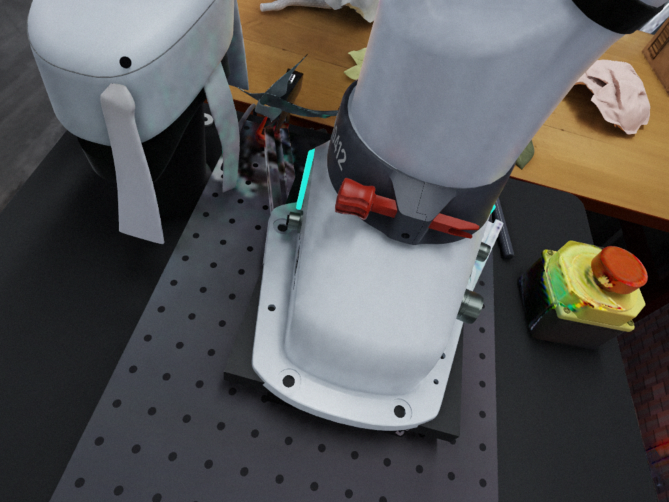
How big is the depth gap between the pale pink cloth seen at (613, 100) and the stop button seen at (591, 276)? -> 0.309 m.
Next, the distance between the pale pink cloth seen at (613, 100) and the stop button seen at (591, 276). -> 0.455 m.
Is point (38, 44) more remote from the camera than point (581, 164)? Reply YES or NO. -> NO.
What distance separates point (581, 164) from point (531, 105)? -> 0.533 m.
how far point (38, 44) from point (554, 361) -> 0.463 m.
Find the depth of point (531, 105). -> 0.216 m.
